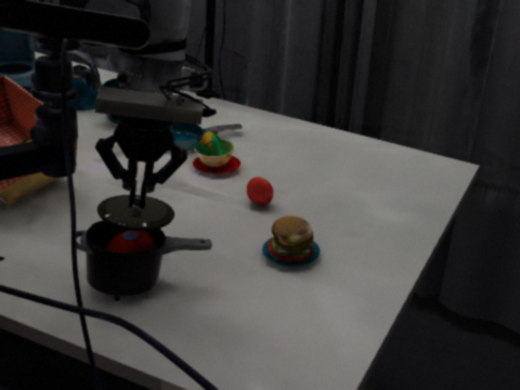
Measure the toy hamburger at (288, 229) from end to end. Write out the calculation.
Actual size ~ 6.6 cm
Edges: (272, 229), (311, 229)
Size in pixels = 311 - 272 = 39 px
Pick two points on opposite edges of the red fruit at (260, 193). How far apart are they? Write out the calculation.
Actual size ~ 5.2 cm
Edges: (260, 177), (260, 204)
Size in pixels = 204 - 177 = 27 px
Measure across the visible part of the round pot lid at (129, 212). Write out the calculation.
Actual size ~ 11.1 cm
Edges: (97, 212), (174, 212)
Size in pixels = 174 - 97 = 77 px
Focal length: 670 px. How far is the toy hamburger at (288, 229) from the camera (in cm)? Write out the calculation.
Distance from the camera = focal length * actual size / size in pixels = 670 * 6.6 / 39 = 113.4 cm
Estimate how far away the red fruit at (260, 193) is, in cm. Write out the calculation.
Distance from the camera = focal length * actual size / size in pixels = 670 * 5.2 / 27 = 129.0 cm
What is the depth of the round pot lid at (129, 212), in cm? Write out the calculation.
Distance from the camera = focal length * actual size / size in pixels = 670 * 11.1 / 77 = 96.6 cm
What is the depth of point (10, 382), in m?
1.841
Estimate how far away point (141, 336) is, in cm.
56.3
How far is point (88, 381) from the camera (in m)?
1.874
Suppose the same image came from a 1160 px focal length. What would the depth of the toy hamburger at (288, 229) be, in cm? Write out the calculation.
Distance from the camera = focal length * actual size / size in pixels = 1160 * 6.6 / 39 = 196.3 cm
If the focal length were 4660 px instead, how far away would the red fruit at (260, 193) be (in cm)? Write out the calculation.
Distance from the camera = focal length * actual size / size in pixels = 4660 * 5.2 / 27 = 897.5 cm
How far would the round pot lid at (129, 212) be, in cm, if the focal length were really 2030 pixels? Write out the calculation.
Distance from the camera = focal length * actual size / size in pixels = 2030 * 11.1 / 77 = 292.6 cm
